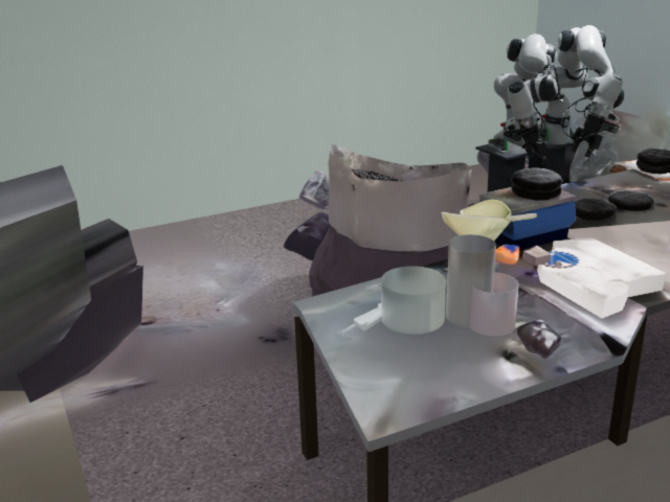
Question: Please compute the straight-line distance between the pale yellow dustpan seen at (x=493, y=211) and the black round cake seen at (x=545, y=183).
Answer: 1.2 feet.

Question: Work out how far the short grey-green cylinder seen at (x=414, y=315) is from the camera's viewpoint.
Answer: 8.3 feet.

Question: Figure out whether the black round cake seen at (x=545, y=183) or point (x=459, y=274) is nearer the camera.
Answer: Point (x=459, y=274).

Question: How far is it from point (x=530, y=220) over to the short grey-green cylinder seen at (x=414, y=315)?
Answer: 2.8 feet.

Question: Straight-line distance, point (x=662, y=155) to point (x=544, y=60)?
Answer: 3.8 feet.

